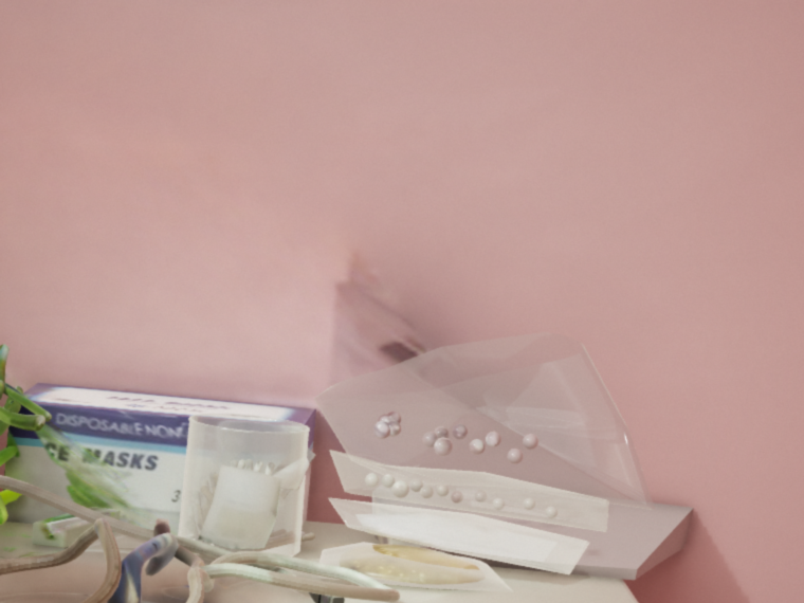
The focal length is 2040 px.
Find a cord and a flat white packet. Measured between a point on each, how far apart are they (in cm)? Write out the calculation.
Cord: pixel (254, 570), depth: about 110.6 cm
Flat white packet: pixel (380, 521), depth: about 130.9 cm
Difference in the image plane: about 6.0 cm
Depth difference = 130.9 - 110.6 = 20.3 cm
Total distance = sqrt(difference in the image plane^2 + depth difference^2) = sqrt(6.0^2 + 20.3^2) = 21.2 cm
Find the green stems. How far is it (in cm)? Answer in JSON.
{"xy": [26, 422], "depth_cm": 123.7}
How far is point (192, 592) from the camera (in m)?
1.04
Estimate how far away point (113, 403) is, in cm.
136.6
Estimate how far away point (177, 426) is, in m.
1.34
